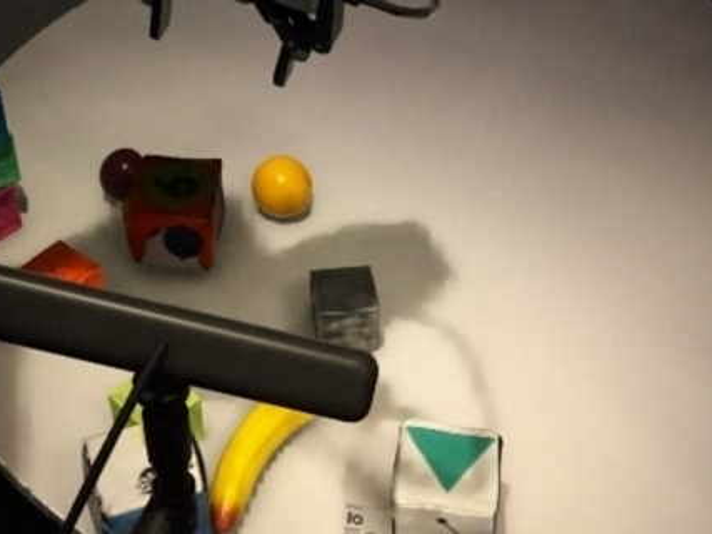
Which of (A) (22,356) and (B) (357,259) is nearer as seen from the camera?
(A) (22,356)

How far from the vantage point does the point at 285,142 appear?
135.4cm

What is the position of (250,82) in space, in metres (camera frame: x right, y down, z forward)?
(-0.115, -0.202, 1.424)

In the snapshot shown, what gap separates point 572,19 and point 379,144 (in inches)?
12.96

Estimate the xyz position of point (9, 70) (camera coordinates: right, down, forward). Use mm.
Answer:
(-380, -215, 1425)

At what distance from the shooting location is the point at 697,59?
1.479 metres

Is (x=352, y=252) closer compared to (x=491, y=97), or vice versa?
(x=352, y=252)

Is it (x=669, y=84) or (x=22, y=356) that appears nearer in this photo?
(x=22, y=356)

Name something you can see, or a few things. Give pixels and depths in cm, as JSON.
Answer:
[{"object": "grey block", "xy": [354, 322], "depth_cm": 113.1}, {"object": "yellow banana", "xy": [232, 496], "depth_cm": 101.0}, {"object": "white cube", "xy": [452, 494], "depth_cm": 95.8}, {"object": "orange plush cube", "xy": [177, 221], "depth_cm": 116.5}]

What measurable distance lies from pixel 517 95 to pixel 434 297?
0.322m

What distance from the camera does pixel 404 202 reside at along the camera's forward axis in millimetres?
1295

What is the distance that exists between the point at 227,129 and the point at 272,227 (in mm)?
157

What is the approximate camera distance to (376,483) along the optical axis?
1.058 meters

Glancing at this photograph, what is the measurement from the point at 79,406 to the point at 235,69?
0.486 meters

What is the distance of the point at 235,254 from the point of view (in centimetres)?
123.7

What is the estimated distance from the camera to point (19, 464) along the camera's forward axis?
41.74 inches

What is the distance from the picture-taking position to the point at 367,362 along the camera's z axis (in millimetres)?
529

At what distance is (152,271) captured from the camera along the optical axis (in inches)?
47.96
